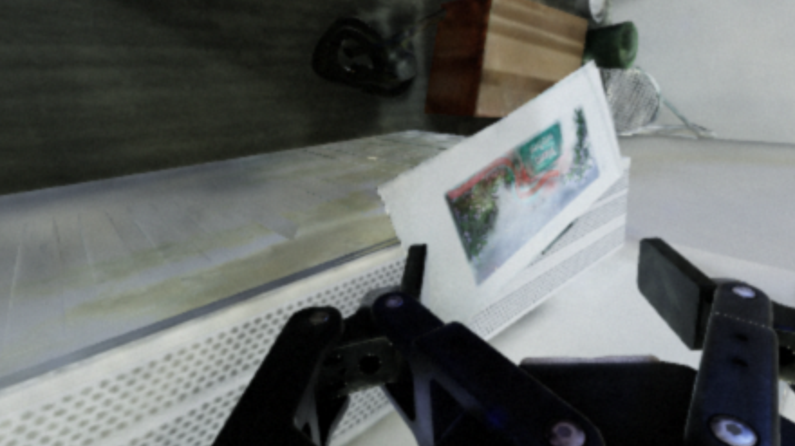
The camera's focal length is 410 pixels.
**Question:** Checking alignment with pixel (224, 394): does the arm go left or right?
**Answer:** left

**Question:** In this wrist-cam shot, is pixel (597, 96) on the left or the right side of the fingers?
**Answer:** right

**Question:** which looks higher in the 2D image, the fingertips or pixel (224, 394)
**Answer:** the fingertips

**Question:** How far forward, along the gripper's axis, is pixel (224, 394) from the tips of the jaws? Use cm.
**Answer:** about 1 centimeter

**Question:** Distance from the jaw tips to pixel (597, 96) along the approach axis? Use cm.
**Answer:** about 29 centimeters

